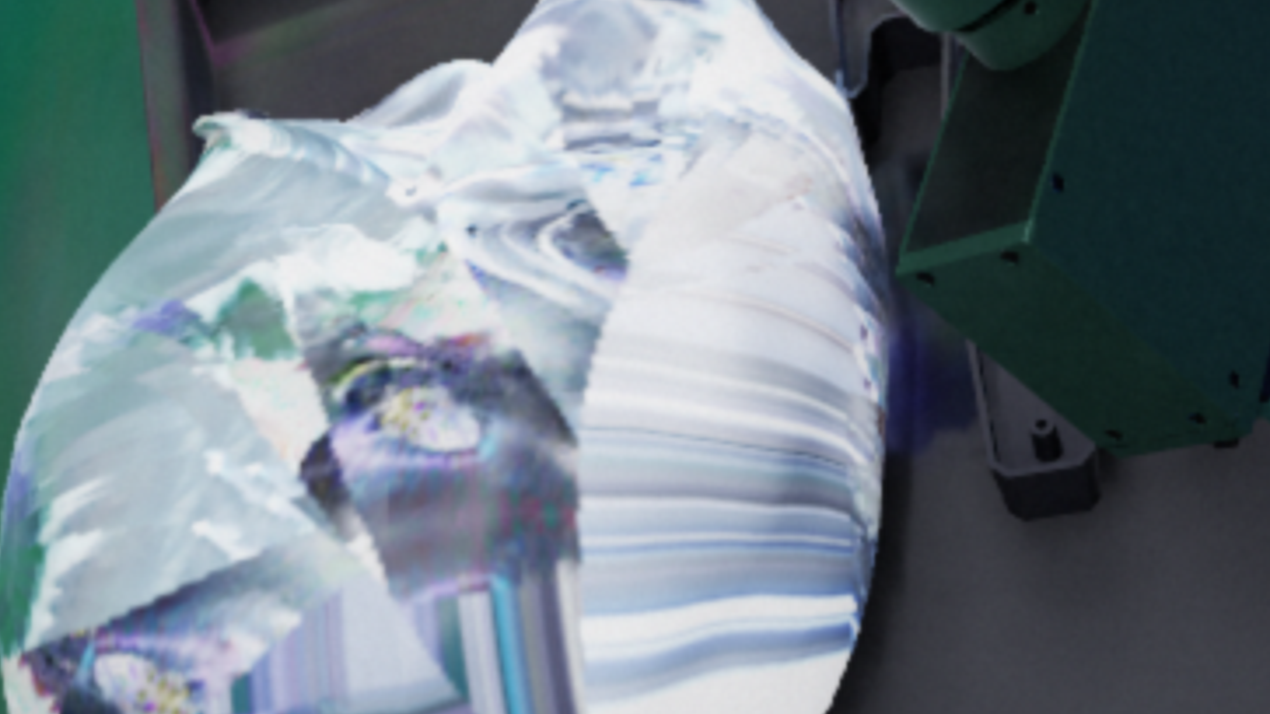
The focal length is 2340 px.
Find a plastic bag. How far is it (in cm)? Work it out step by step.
Position in the image: (341, 414)
Edge pixels: (46, 369), (887, 369)
Apparent span = 887 - 46 = 841 px
Physical span ~ 24.5 cm
Distance = focal length * physical span / apparent span = 2340 * 24.5 / 841 = 68.2 cm
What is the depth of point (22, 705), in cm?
63.9
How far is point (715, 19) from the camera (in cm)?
76.9
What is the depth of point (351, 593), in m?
0.598
